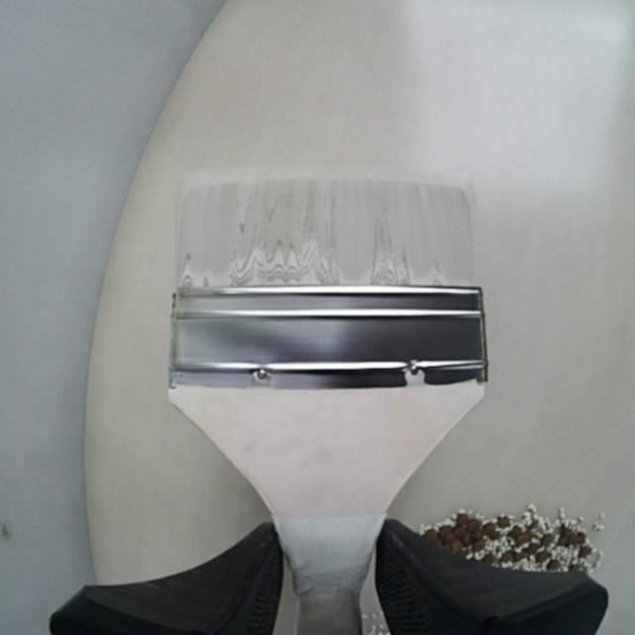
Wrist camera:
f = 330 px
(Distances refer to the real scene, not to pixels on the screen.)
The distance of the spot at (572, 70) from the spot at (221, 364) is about 0.288 m.
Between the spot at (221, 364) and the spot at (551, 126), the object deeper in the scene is the spot at (551, 126).
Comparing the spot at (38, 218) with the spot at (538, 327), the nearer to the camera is the spot at (538, 327).
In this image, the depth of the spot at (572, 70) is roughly 0.134 m.
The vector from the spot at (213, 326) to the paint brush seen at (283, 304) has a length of 0.020 m.
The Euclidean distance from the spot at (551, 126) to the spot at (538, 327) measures 0.130 m.
